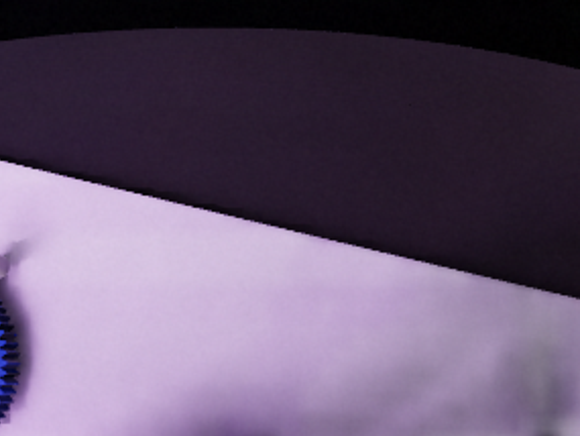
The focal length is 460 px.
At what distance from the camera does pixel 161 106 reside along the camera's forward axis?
0.166m

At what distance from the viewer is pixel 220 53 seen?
0.580ft

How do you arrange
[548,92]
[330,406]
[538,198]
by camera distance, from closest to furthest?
1. [330,406]
2. [538,198]
3. [548,92]

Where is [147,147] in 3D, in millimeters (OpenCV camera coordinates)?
(-52, -26, 160)

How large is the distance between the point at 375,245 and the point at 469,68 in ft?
0.326

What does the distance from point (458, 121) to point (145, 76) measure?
0.130m

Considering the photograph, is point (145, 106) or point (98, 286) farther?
point (145, 106)

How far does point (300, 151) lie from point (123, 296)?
0.265 feet

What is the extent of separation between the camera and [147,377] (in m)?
0.128

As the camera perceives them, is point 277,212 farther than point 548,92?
No

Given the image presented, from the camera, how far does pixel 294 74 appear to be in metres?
0.177

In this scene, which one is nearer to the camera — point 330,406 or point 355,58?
point 330,406

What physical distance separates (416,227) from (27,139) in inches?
5.98

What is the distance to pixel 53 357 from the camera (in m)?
0.126

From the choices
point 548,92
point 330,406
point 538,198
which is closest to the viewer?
point 330,406

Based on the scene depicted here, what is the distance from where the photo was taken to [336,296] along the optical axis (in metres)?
0.144

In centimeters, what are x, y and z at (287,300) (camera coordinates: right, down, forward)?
(0.0, 2.6, 14.1)

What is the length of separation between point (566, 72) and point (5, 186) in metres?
0.264

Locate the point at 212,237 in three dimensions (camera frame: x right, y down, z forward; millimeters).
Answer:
(-25, 6, 145)

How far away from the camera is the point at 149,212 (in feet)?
0.476

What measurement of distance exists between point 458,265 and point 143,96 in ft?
0.444

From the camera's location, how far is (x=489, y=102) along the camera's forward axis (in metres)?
0.185

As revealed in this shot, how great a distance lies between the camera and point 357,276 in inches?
5.77
